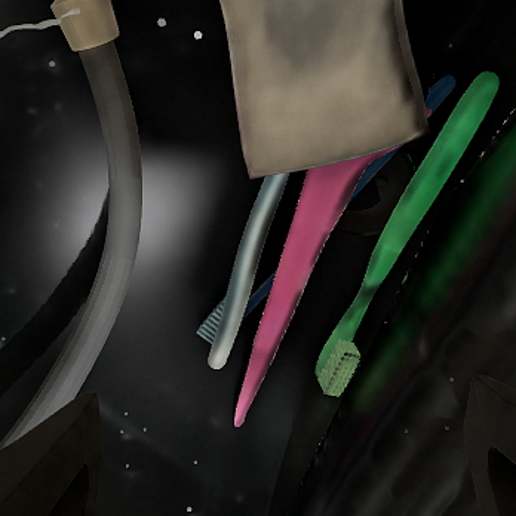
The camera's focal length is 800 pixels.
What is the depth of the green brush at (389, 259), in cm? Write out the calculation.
True span ≈ 17.3 cm
Edges: (323, 390), (485, 71)
Apparent span = √((485 − 323)² + (390 − 71)²) = 358 px
Distance = focal length × true span ÷ apparent span = 800 × 17.3 ÷ 358 = 38.7 cm
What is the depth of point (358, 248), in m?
0.42
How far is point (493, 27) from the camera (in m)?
0.35
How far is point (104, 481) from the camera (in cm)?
43.6
